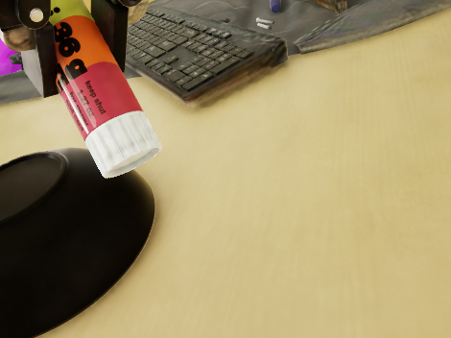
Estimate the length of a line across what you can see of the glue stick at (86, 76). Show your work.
Actual size: about 2.9 cm
Edge pixels: (58, 92), (116, 61)
Size in pixels = sqrt((116 - 58)^2 + (92 - 61)^2) = 66 px
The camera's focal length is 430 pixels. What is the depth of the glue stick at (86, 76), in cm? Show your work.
Distance = focal length * actual size / size in pixels = 430 * 2.9 / 66 = 18.9 cm
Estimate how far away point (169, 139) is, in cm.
45.0
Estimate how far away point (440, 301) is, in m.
0.226
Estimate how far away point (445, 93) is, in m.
0.372
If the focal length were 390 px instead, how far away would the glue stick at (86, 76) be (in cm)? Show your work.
Distance = focal length * actual size / size in pixels = 390 * 2.9 / 66 = 17.1 cm
